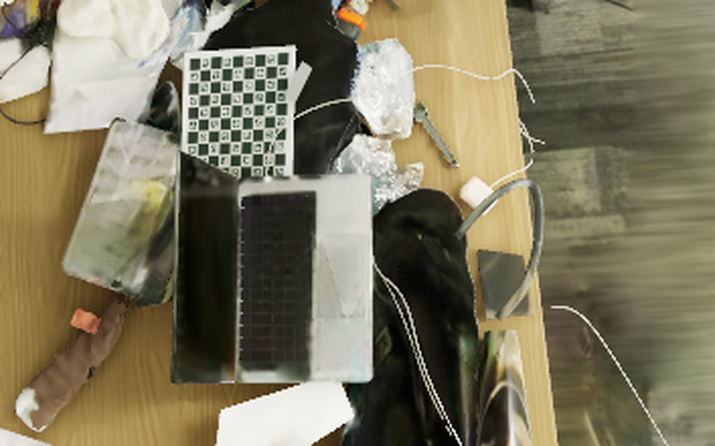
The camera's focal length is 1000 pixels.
How far off is the shiny tapered container at (503, 388) from whoever took this picture? Roughly 1.66 m
What depth would a depth sensor at the camera report for the laptop at (310, 270)? Roughly 1.67 m
Camera-to-white cloth at (108, 9) range? Roughly 1.86 m
please estimate depth for the surface at (462, 177) Roughly 1.79 m
